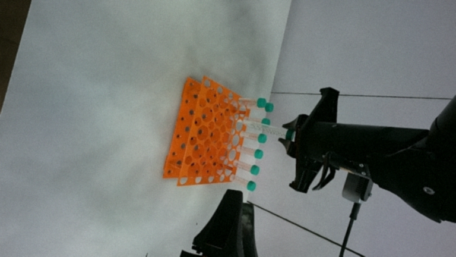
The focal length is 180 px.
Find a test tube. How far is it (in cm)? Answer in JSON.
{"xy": [278, 131], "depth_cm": 34.6}
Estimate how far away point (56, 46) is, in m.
0.216
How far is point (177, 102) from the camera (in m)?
0.354
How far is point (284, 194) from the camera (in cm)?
55.8
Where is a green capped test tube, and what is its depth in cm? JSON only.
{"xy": [244, 133], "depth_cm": 42.6}
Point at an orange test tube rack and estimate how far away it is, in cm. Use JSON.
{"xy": [188, 170], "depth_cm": 38.9}
